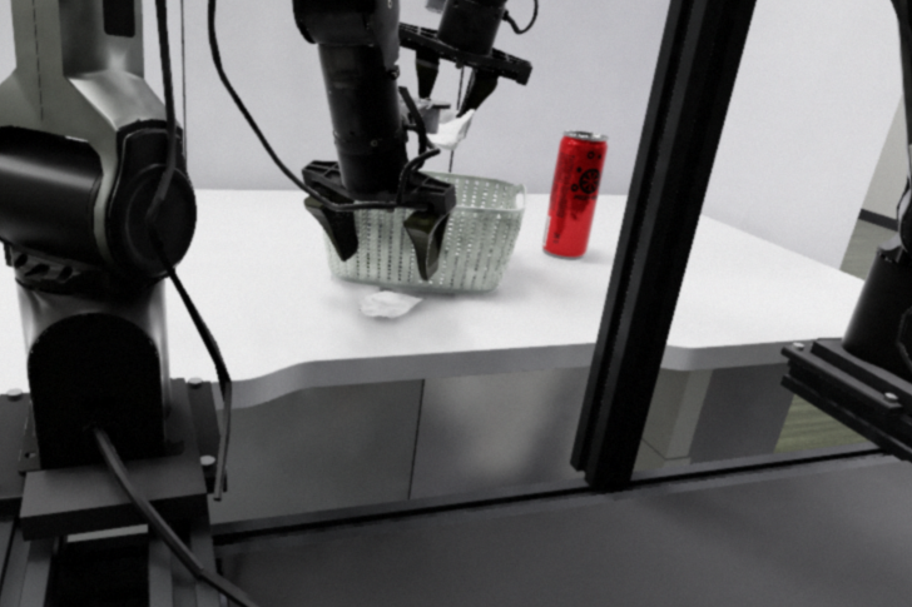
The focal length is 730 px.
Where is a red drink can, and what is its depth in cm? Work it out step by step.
Position in the image: (568, 188)
Edges: (561, 259), (586, 131)
Size in the image = √((586 - 561)² + (259 - 131)²) = 130 px
Real size ≈ 15.5 cm
Depth = focal length · real size / size in the image = 730 · 15.5 / 130 = 87.0 cm
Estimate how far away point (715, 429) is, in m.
1.222
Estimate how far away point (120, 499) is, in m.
0.347
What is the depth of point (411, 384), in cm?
132.8
